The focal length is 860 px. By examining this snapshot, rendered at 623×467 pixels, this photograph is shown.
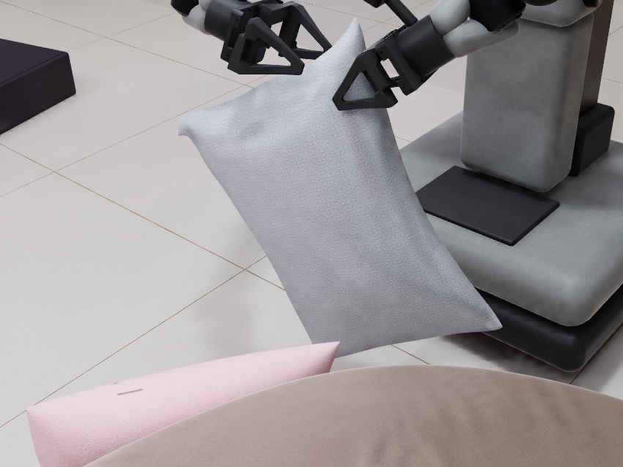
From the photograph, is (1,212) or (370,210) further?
(1,212)

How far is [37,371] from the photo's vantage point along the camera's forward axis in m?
1.368

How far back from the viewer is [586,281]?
3.946ft

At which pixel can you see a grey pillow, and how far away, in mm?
[381,246], 1052 mm

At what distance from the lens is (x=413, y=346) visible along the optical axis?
1.388 m

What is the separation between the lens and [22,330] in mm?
1457

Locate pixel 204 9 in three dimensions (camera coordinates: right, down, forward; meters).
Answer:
(-0.129, -0.272, 1.043)

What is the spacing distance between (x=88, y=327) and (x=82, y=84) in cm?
107.1

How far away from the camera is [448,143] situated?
154.7 cm

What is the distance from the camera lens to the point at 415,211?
104.9cm

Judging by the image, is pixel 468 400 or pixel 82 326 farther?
pixel 82 326

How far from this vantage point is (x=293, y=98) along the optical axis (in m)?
1.012

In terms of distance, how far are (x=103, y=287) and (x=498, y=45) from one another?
31.57 inches

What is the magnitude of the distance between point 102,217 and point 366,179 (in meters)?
0.880

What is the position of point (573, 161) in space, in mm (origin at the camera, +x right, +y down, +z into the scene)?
(432, -119, 1416)

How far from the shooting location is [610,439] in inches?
25.92

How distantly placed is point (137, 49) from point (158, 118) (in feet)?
1.631
